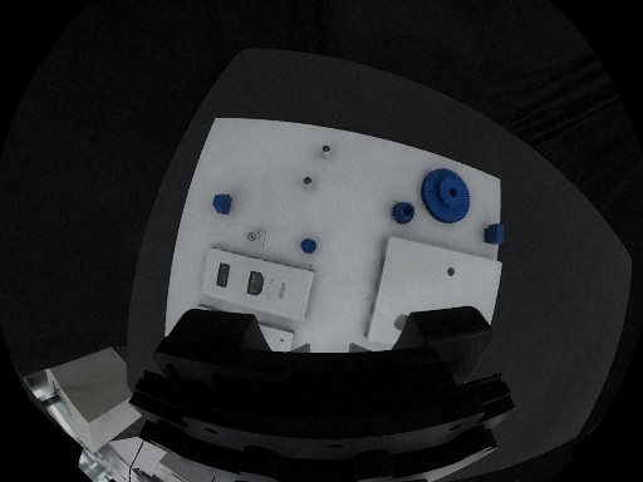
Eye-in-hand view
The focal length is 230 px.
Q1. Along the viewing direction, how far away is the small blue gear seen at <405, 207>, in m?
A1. Maybe 0.222 metres.

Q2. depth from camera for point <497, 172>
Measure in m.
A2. That's 0.242 metres.

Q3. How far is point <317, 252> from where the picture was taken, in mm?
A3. I'd say 228 millimetres.

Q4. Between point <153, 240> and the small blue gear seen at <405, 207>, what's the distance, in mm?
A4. I'd say 303 millimetres.

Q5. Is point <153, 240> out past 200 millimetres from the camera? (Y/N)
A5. Y

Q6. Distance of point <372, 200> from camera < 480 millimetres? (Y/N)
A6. Y

